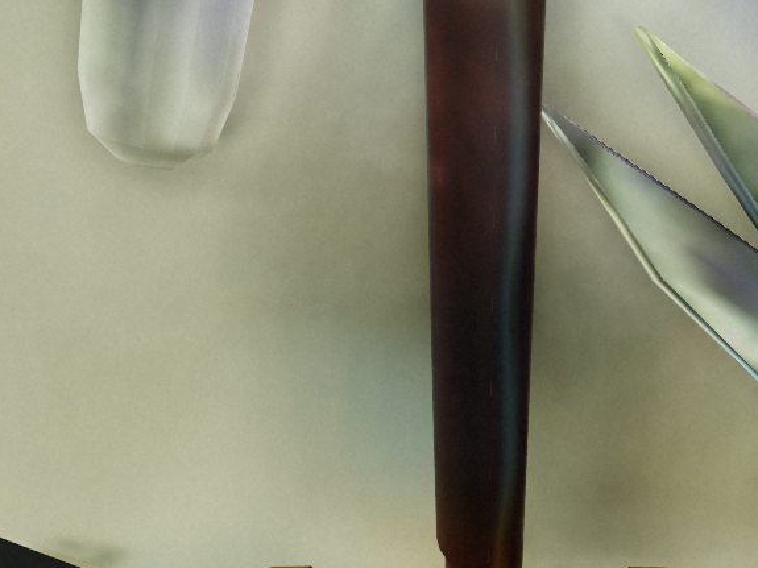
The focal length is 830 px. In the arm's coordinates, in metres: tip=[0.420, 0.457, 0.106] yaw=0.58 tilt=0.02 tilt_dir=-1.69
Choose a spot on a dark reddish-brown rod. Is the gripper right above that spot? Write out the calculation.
Dark reddish-brown rod: pixel (475, 150)
Going straight down, the gripper lands at: (471, 514)
Gap right in the image: about 0.000 m
Gap up in the image: about 0.045 m
Image right, in the arm's axes = (cos(yaw), sin(yaw)) = (cos(0.58), sin(0.58)) = (0.836, 0.548)
Image up, in the arm's axes = (-sin(yaw), cos(yaw)) = (-0.548, 0.836)
Move = gap right * image right + gap up * image up = 0.000 * (0.836, 0.548) + 0.045 * (-0.548, 0.836) = (-0.025, 0.038) m
New position = tip + move = (0.420, 0.457) + (-0.025, 0.038) = (0.395, 0.495) m
Length of the move = sqrt((-0.025)^2 + 0.038^2) = 0.045 m
Lined up (within 0.02 m)? 0.045 >= 0.02, so no
